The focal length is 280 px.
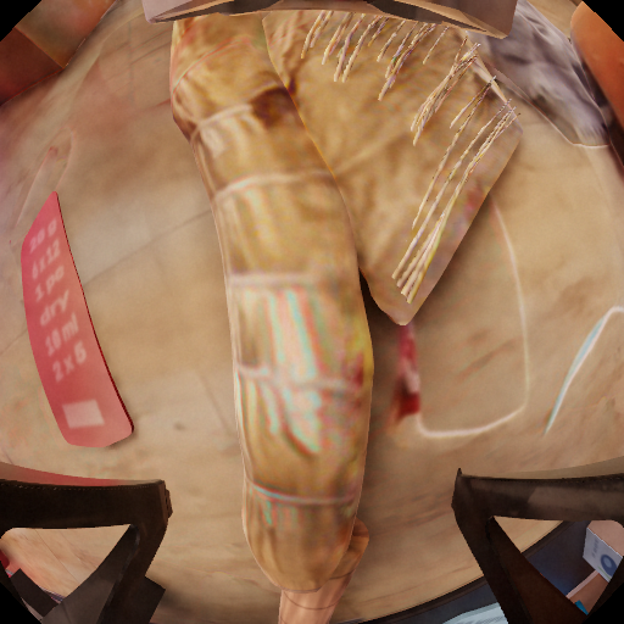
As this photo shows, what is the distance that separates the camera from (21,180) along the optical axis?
0.119 meters

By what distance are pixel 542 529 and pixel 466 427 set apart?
16.2cm

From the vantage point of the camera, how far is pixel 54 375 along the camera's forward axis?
12.0 centimetres

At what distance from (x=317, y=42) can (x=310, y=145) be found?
0.175 ft

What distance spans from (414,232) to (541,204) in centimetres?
11.2

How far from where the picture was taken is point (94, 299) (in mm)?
122

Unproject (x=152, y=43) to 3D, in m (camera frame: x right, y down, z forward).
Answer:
(-0.117, -0.197, 0.117)

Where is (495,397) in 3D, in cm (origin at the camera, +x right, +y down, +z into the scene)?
(9.7, 4.5, 12.4)

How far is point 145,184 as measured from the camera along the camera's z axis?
0.120 meters

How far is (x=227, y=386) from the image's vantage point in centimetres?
12.3

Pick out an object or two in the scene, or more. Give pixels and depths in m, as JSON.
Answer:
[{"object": "straw hand broom", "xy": [296, 126], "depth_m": 0.079}, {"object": "flat red label", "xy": [74, 340], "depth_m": 0.120}]

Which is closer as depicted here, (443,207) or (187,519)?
(443,207)

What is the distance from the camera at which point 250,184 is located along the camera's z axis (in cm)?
7.5

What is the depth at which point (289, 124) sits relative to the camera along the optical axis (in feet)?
0.257

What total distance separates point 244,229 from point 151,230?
7.7 cm

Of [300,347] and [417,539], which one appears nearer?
[300,347]

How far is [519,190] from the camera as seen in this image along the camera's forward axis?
0.396 ft
